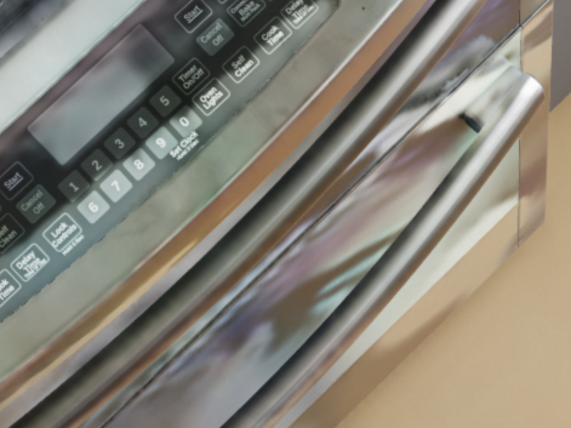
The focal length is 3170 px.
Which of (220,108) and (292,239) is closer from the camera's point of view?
(220,108)

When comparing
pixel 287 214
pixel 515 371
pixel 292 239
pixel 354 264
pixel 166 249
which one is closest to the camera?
pixel 166 249

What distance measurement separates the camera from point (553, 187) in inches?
111.40

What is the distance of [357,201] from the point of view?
232.8cm

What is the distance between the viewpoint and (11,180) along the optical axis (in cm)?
187.2

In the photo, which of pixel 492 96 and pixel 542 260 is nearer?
pixel 492 96

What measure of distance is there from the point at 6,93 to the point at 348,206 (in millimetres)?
500

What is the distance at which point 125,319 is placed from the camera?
2.130 m

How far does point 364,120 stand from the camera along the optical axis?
2.033 metres

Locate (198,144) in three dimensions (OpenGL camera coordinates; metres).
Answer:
(-0.052, 0.041, -1.896)

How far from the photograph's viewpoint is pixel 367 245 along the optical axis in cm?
242.3

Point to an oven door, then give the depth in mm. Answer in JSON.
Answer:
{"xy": [342, 325], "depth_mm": 2309}

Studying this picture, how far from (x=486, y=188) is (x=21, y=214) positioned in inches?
29.97

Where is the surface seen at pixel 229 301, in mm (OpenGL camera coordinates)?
(-40, -63, -2271)

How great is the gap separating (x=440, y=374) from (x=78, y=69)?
0.948 m

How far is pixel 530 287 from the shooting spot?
2795mm

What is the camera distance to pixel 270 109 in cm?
190.2

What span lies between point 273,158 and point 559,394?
894 mm
